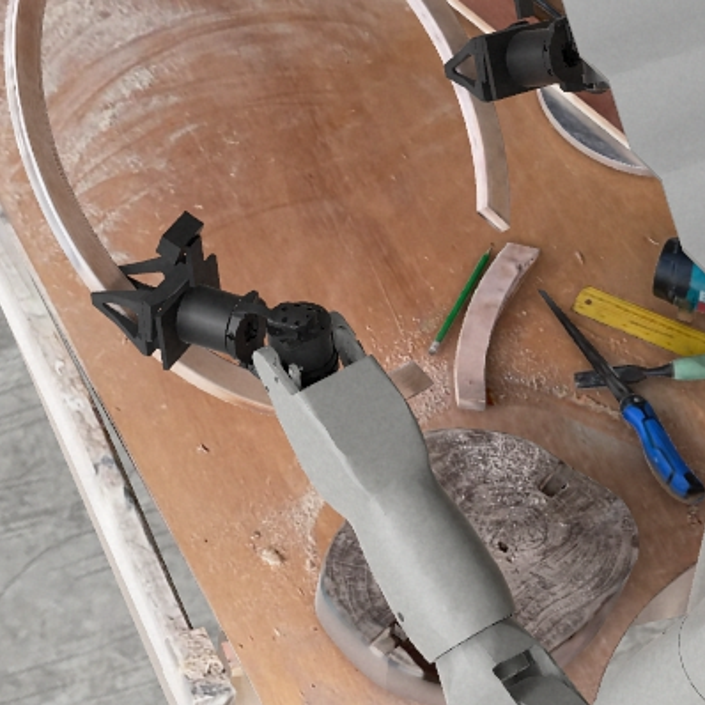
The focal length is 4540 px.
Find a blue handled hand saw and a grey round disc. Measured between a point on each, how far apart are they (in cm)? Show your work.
Blue handled hand saw: at (666, 466), depth ≈ 460.4 cm
Grey round disc: at (606, 144), depth ≈ 486.0 cm
Difference in the image plane ≈ 35.0 cm
Depth difference = 486.0 - 460.4 = 25.6 cm
Distance = √(difference in the image plane² + depth difference²) = √(35.0² + 25.6²) = 43.4 cm
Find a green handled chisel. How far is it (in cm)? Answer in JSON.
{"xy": [695, 371], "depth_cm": 467.8}
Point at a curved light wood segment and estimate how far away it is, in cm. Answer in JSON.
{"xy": [509, 264], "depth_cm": 475.4}
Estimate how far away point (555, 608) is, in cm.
446.0
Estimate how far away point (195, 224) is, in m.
4.221
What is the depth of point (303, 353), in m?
4.196
